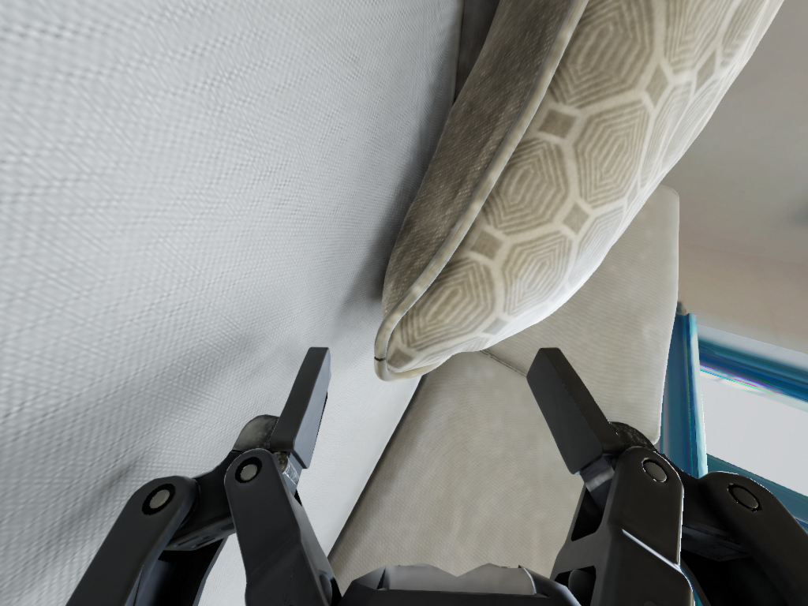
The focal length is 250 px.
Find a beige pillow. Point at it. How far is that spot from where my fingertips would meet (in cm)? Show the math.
Where the fingertips would meet: pixel (431, 338), depth ≈ 11.6 cm
Beige pillow: pixel (634, 106), depth ≈ 11.0 cm
Ahead = object depth - fingertip depth = 11.0 - 11.6 = -0.6 cm
Right of the fingertips ≈ 8.8 cm
Down from the fingertips ≈ -10.1 cm
Total distance = √(ahead² + right² + down²) = √((-0.6)² + 8.8² + (-10.1)²) = 13.4 cm
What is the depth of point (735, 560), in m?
0.062
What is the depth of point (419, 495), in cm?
36.7
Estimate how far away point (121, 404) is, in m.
0.062
